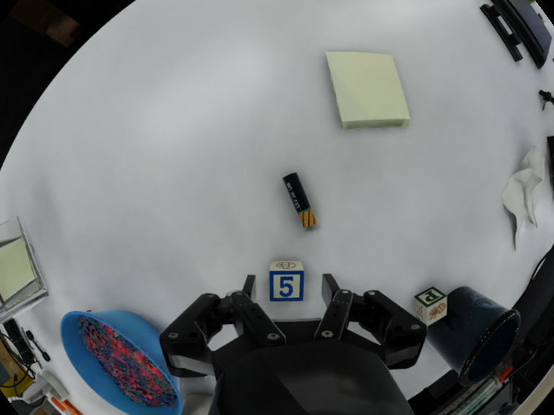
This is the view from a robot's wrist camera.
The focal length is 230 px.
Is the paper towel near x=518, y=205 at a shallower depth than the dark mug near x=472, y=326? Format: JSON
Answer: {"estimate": false}
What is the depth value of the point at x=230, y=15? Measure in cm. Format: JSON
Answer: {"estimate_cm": 19.4}
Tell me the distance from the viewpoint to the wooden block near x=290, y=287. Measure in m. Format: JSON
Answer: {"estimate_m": 0.188}
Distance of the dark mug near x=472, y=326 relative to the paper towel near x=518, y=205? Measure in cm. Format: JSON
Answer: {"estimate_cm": 20.3}
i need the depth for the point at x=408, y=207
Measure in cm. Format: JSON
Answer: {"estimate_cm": 21.3}
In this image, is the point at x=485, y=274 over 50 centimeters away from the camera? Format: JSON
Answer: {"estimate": false}
